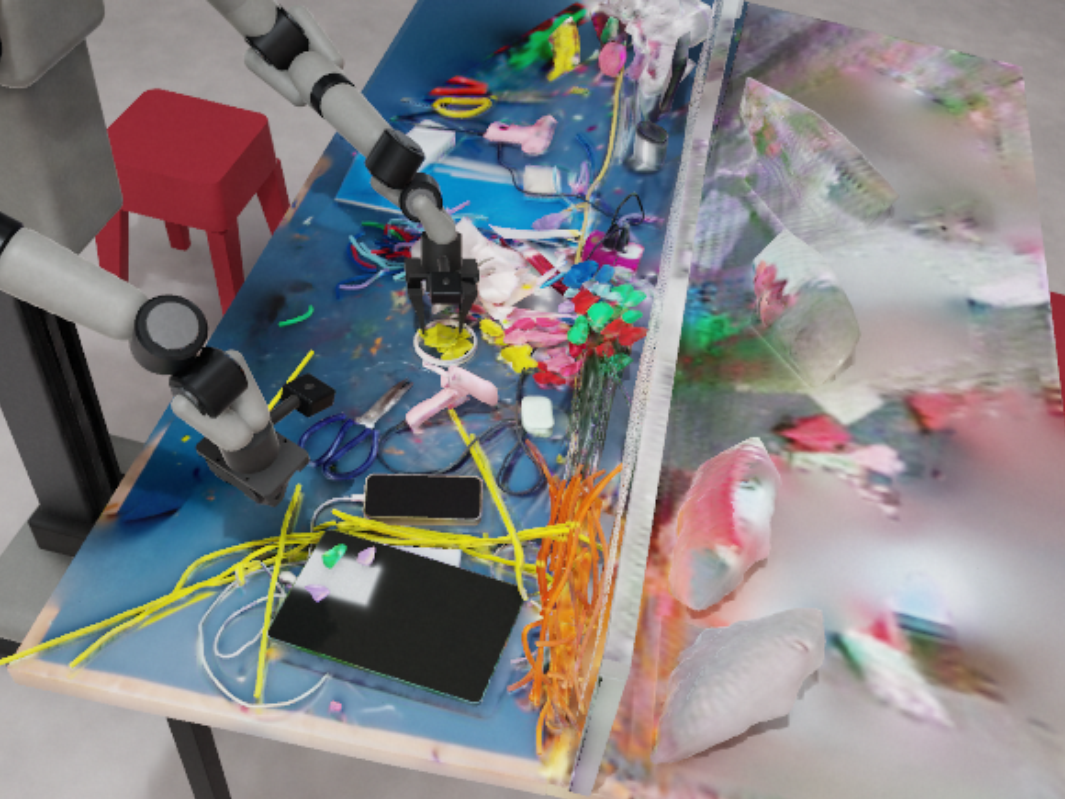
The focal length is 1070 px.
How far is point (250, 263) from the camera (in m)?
2.875
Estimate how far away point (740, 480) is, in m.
1.374
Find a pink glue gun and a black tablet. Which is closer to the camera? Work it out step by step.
Pink glue gun: pixel (535, 136), depth ≈ 191.9 cm
Black tablet: pixel (388, 614), depth ≈ 123.9 cm
Depths: 123.9 < 191.9
Closer to the camera: black tablet
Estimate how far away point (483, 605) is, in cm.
126.6
